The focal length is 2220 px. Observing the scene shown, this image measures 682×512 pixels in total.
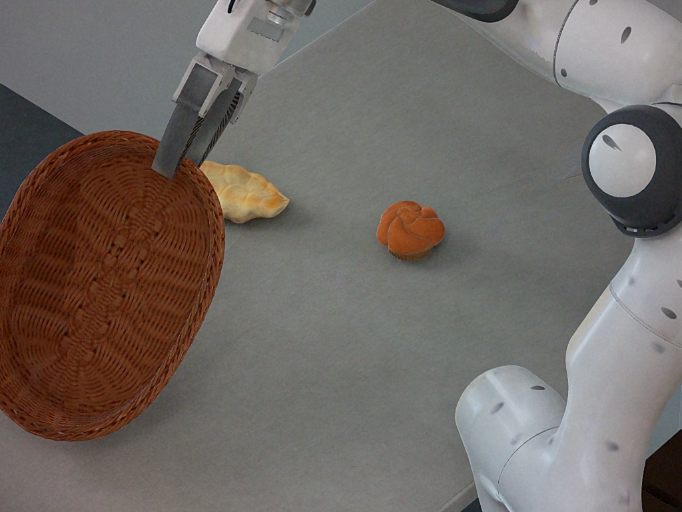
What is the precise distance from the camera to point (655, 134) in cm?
202.2

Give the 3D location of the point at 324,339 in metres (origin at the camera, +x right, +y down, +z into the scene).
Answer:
(-0.019, 0.095, 2.552)

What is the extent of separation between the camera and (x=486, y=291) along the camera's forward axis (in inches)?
102.36

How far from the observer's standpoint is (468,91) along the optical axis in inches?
113.78

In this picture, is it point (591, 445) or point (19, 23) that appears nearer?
point (591, 445)

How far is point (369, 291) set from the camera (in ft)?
8.560

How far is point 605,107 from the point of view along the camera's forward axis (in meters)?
2.134

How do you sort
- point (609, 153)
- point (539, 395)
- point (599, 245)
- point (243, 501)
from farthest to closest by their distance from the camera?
point (599, 245), point (243, 501), point (539, 395), point (609, 153)

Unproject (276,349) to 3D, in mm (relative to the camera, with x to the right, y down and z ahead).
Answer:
(-74, 107, 2543)

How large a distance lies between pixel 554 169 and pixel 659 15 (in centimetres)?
66.8

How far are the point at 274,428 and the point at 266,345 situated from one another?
133 millimetres

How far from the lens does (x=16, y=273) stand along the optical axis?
242.2 centimetres

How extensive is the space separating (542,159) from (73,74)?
4.873 ft

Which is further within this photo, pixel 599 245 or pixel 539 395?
pixel 599 245

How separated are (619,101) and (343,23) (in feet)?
3.115

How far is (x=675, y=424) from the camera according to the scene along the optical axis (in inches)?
129.64

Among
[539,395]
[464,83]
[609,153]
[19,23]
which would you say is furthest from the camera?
[19,23]

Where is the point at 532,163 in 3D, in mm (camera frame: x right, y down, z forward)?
(239, -116, 2773)

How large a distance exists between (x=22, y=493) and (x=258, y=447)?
259 millimetres

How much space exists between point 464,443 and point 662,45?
0.452m

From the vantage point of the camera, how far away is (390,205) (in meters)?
2.726

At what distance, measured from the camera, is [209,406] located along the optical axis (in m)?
2.480
